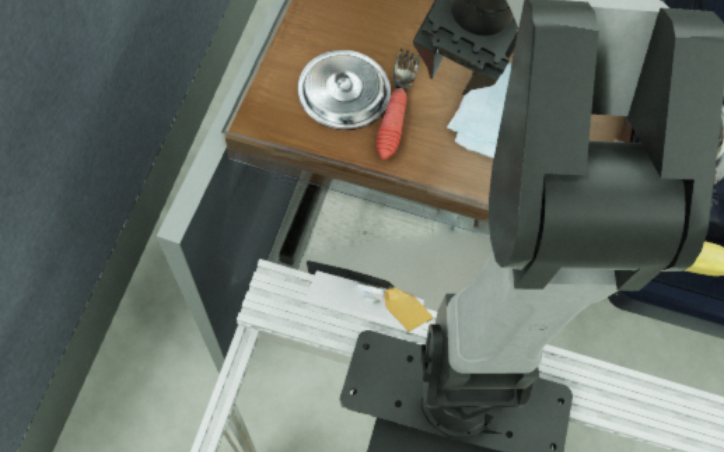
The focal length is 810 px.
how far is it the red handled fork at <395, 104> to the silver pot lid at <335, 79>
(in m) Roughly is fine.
0.07 m
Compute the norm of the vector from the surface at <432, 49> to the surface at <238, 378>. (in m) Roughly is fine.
0.34 m
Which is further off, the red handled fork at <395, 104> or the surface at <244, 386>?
the surface at <244, 386>
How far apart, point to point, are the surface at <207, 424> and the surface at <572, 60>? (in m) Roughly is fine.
0.52 m
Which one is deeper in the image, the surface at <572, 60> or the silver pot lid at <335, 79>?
the silver pot lid at <335, 79>
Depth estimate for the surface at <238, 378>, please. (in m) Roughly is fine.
0.75 m
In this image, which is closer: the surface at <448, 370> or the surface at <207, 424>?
the surface at <448, 370>
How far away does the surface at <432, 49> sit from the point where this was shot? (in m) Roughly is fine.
0.71 m
